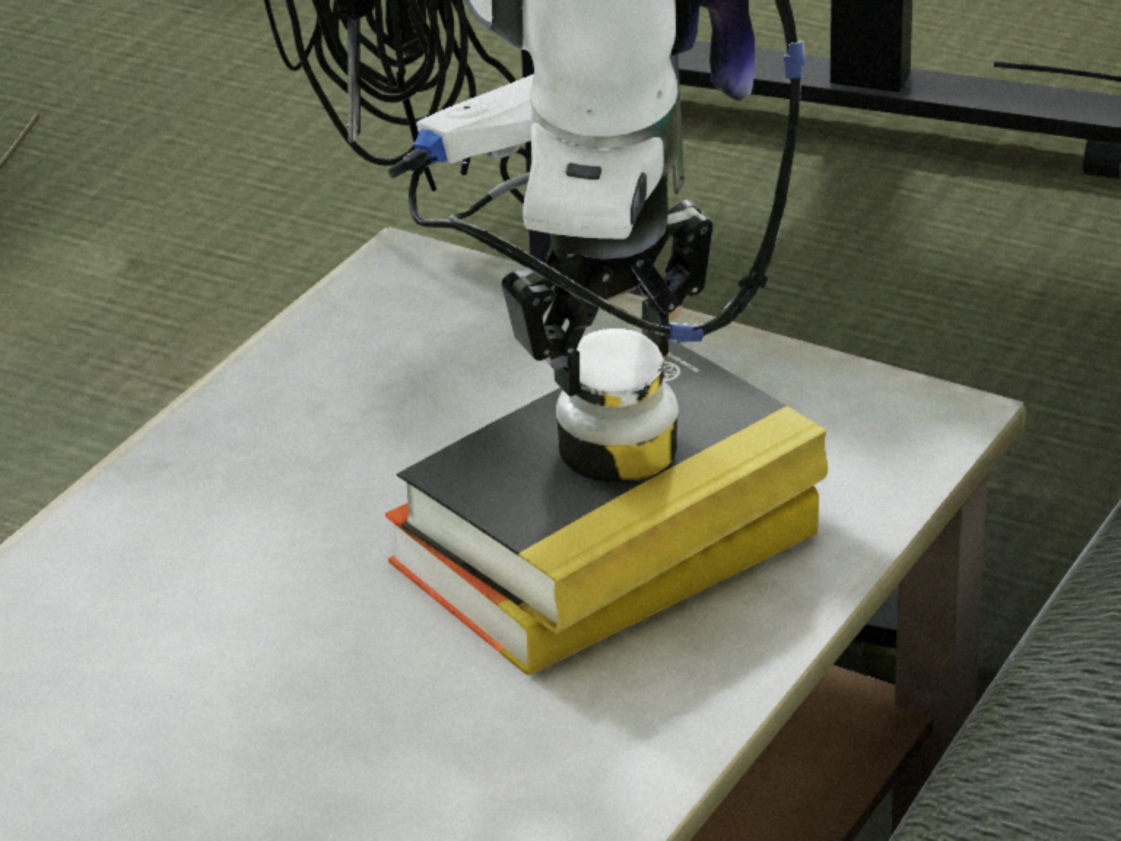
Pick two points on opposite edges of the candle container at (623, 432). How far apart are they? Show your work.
Real span ~ 7.8 cm
Edge pixels: (559, 440), (677, 428)
Span in pixels = sqrt((677 - 559)**2 + (440 - 428)**2) = 119 px
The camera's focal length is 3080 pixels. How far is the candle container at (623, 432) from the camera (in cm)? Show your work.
Distance = focal length * real span / span in pixels = 3080 * 7.8 / 119 = 201.9 cm
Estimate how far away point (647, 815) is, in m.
1.869
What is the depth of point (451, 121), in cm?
190.5
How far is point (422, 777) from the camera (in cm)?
190.5
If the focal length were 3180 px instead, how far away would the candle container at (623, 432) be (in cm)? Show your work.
Distance = focal length * real span / span in pixels = 3180 * 7.8 / 119 = 208.4 cm
